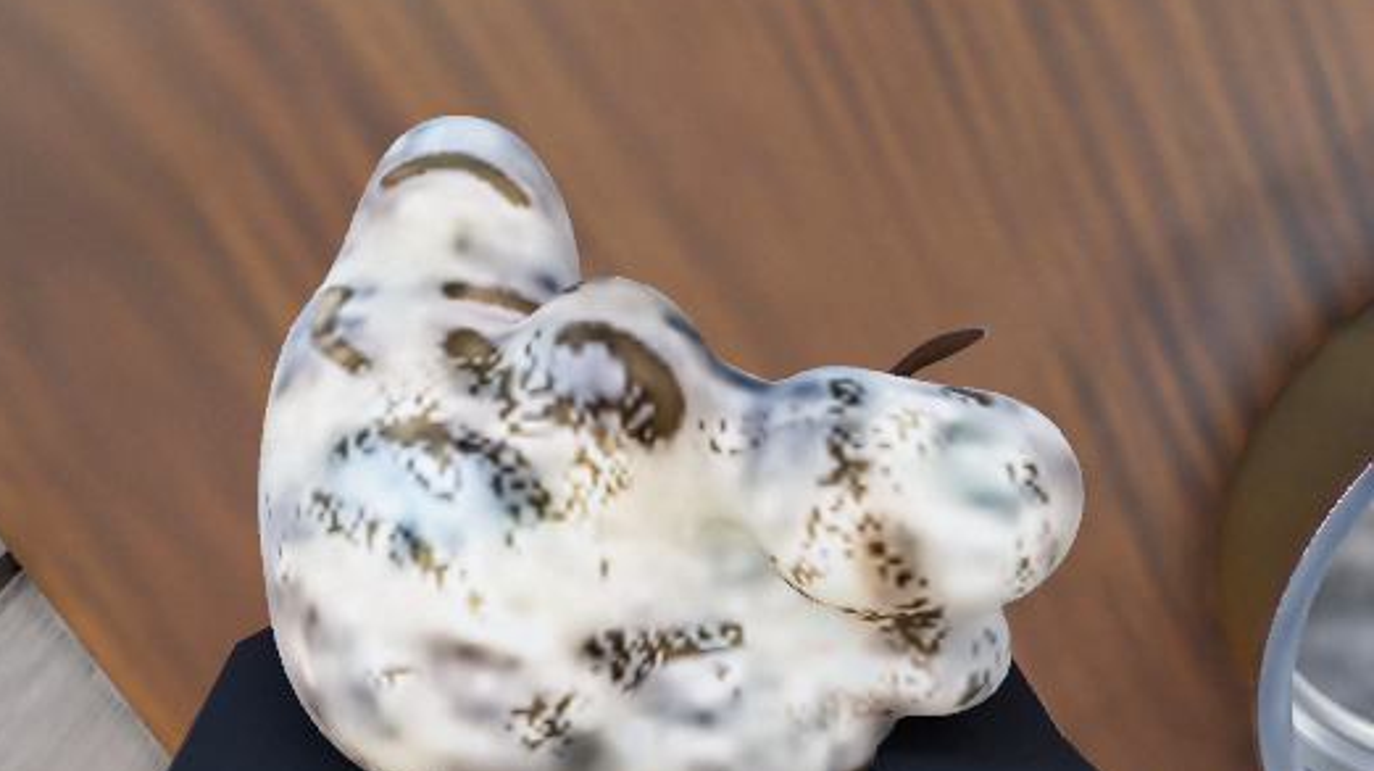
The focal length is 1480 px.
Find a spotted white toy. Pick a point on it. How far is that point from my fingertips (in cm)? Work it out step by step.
Where the fingertips would meet: at (612, 713), depth ≈ 11.2 cm
Spotted white toy: at (459, 477), depth ≈ 8.2 cm
Forward = object depth − fingertip depth = 8.2 − 11.2 = -3.0 cm
Right of the fingertips ≈ -1.0 cm
Down from the fingertips ≈ -2.3 cm
Straight-line distance = √(forward² + right² + down²) = √((-3.0)² + (-1.0)² + (-2.3)²) = 3.9 cm
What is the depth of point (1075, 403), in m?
0.190
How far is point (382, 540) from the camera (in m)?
0.082
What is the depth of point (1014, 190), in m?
0.179
